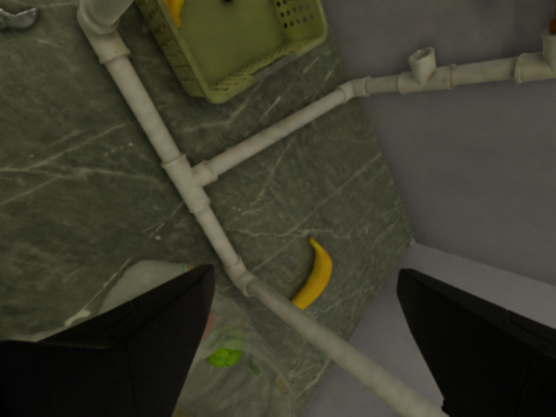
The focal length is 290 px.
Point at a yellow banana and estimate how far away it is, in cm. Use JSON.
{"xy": [323, 268], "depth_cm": 59.0}
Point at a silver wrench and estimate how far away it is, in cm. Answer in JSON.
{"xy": [19, 17], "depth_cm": 27.2}
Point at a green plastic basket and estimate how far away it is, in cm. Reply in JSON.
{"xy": [226, 33], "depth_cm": 39.9}
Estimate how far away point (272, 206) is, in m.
0.517
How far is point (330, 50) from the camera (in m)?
0.522
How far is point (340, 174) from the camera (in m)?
0.611
